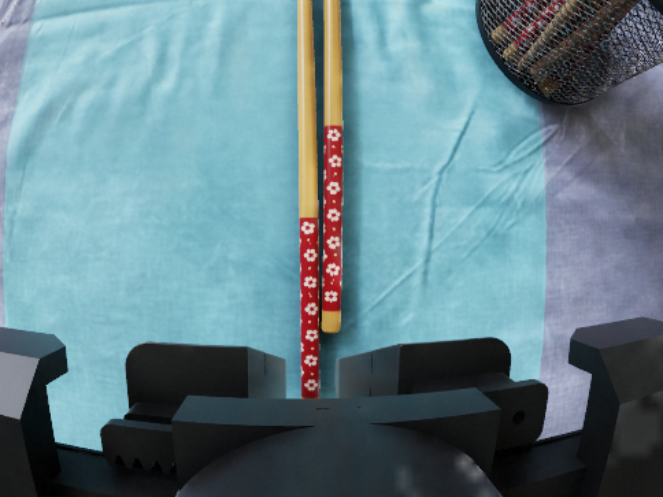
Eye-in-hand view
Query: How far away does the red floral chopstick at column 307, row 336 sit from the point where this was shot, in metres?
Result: 0.167 m
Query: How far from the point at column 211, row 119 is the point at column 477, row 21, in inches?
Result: 5.3 in
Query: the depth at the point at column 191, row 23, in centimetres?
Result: 16.5 cm
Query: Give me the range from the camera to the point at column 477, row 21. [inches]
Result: 6.9 in
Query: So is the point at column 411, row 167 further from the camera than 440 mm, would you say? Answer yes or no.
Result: No
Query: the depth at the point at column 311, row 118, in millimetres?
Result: 165 mm
